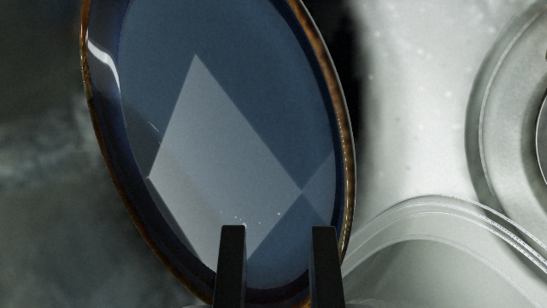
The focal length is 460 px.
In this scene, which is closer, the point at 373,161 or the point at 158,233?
the point at 373,161

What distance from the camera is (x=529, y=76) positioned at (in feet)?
0.507

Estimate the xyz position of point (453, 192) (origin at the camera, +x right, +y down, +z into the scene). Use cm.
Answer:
(7.1, 1.5, 18.4)

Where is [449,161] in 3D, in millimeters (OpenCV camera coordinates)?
(69, 3, 181)

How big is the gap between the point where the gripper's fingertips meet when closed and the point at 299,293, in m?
0.101

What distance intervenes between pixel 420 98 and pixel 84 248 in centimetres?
25.7

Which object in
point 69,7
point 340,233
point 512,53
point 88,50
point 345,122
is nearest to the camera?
point 512,53

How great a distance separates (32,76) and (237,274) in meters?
0.259

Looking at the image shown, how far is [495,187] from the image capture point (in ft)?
0.576

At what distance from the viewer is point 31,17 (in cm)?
27.7

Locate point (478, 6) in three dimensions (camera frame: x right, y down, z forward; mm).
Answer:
(68, -49, 155)

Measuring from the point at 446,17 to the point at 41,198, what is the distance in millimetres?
300

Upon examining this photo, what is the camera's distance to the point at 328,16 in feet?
0.642

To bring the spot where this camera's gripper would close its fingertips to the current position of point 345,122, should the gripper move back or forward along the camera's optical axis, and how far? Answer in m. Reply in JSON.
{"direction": "forward", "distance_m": 0.032}

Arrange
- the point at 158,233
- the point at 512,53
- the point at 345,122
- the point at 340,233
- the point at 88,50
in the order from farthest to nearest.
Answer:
1. the point at 158,233
2. the point at 88,50
3. the point at 340,233
4. the point at 345,122
5. the point at 512,53

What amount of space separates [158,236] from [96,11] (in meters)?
0.156

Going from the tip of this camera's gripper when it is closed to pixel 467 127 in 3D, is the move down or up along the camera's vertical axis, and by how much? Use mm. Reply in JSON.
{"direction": "up", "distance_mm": 40}

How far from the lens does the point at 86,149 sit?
367 millimetres

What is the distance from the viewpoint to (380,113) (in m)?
0.195

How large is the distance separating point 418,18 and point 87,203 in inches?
10.89

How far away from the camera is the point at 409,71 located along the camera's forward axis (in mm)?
180

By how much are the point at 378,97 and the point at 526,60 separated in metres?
0.057

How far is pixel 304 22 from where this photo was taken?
0.175 meters

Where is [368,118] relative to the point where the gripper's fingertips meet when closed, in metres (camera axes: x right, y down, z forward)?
(0.039, -0.045, 0.055)

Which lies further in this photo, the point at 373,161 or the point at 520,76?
the point at 373,161

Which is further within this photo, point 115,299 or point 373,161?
point 115,299

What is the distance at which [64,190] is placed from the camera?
1.143 feet
